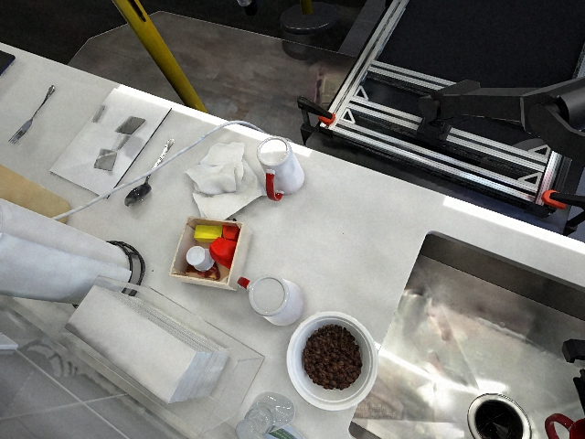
The coffee beans seen at [343, 338] or the white board seen at [97, 163], which one's closer? coffee beans
the white napkin seen at [230, 184] further from lens than the white bowl seen at [303, 389]
Answer yes or no. Yes.
Determine whether the red white mug seen at [282, 184] or the clear napkin holder seen at [235, 385] is closer to the camera. clear napkin holder
Find the distance between pixel [336, 60] and the camera. Give it in m. 2.003
